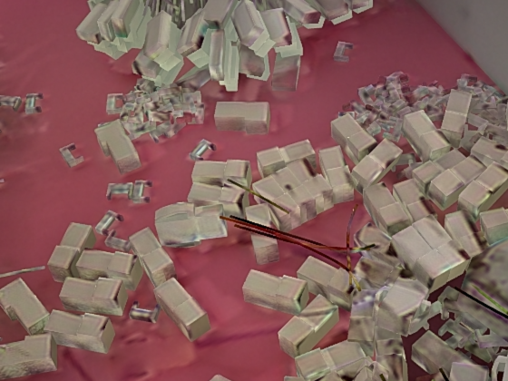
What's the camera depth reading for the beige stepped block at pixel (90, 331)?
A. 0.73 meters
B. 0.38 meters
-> B
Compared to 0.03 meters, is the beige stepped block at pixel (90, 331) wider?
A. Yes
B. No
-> B
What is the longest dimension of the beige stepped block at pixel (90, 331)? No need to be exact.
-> 0.03 meters
